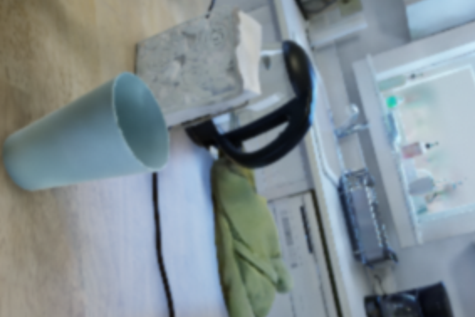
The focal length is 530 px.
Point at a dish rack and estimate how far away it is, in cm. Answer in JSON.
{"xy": [368, 239], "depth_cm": 207.6}
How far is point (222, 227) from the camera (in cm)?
86.8
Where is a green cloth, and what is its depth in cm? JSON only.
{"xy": [254, 299], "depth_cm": 84.8}
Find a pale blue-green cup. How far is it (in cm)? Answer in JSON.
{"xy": [79, 146], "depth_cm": 43.3}
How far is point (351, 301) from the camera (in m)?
1.830
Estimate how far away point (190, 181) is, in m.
0.841
